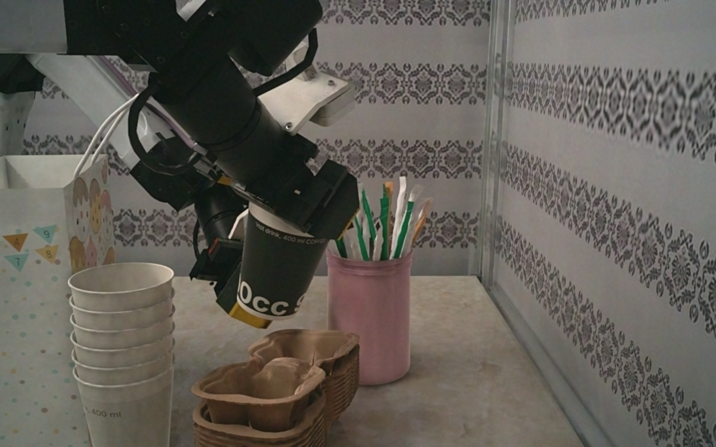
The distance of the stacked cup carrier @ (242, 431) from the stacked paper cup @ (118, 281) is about 194 mm.
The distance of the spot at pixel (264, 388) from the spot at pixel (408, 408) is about 199 mm.
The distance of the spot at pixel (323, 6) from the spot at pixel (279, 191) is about 712 mm.
